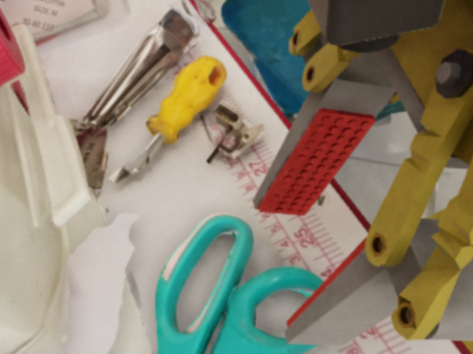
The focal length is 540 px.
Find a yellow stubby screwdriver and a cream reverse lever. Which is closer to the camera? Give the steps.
Yellow stubby screwdriver: at (198, 79), depth ≈ 31.1 cm
Cream reverse lever: at (58, 161), depth ≈ 23.2 cm
Comparison: 23.2 < 31.1
Closer: cream reverse lever
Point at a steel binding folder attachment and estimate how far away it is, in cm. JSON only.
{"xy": [150, 63], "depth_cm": 34.1}
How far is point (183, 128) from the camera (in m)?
0.325
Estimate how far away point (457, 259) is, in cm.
11.3
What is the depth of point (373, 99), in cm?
18.1
